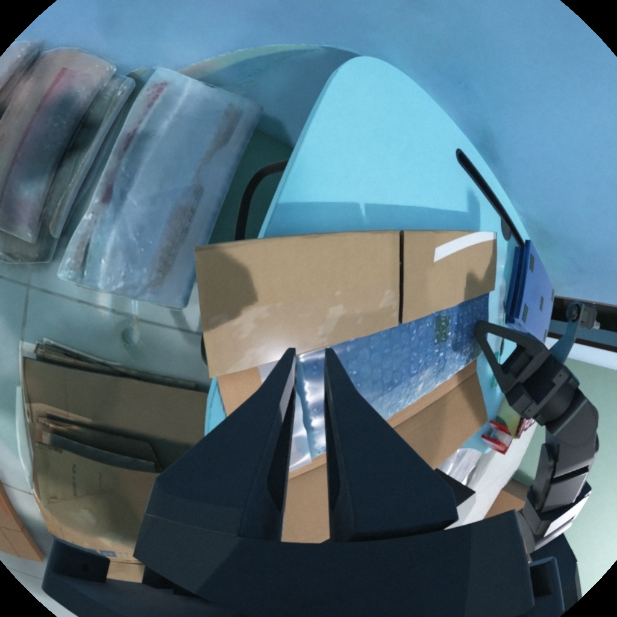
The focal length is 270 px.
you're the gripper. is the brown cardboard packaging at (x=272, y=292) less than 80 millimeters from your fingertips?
Yep
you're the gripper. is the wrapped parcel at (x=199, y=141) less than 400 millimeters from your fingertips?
Yep
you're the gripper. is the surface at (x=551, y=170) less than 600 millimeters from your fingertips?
Yep
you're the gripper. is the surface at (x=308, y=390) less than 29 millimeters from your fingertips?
Nope
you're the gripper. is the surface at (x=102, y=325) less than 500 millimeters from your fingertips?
Yep
